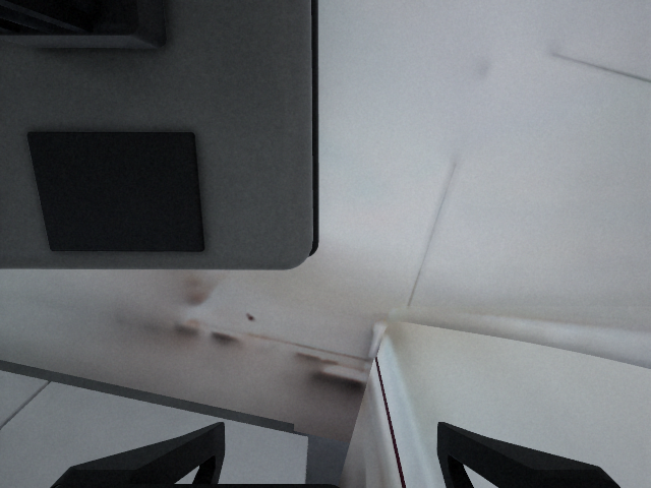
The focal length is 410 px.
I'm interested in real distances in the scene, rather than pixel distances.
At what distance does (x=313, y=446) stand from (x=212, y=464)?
2.561 feet

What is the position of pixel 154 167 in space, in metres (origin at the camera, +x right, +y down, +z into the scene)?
(-0.207, -0.093, 0.489)

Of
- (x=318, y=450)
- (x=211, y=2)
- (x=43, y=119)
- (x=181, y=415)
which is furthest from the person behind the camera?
(x=318, y=450)

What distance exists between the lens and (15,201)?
20.07 inches

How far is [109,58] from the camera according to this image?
461mm

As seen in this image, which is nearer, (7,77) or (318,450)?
(7,77)

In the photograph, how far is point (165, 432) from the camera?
60.0cm

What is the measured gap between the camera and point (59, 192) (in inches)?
19.64

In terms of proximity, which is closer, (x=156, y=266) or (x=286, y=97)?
(x=286, y=97)

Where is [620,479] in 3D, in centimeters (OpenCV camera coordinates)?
(31.5, 25.1, 43.3)

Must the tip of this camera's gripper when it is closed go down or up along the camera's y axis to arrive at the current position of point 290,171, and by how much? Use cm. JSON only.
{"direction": "up", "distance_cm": 17.1}

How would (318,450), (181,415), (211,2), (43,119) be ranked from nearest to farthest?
(211,2), (43,119), (181,415), (318,450)

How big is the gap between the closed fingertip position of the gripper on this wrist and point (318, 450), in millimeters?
776

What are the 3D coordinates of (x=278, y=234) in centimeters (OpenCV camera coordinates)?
(-6.1, -1.2, 52.0)

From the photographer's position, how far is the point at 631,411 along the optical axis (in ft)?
1.871

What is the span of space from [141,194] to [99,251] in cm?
10.0

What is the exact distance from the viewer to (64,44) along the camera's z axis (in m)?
0.431

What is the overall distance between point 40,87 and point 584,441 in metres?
0.762

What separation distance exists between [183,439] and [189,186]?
40.5cm

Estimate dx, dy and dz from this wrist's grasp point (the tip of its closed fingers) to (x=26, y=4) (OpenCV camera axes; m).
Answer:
(-0.217, -0.253, 0.121)

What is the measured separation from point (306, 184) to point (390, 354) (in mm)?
312

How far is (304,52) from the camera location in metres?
0.474

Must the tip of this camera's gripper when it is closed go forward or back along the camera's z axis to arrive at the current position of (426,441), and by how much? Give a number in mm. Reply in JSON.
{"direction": "forward", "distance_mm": 279}

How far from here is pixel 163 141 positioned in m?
0.481

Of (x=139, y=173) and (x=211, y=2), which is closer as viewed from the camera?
(x=211, y=2)

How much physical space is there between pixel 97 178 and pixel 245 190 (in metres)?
0.179

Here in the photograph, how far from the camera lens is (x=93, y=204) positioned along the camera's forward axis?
1.651 feet
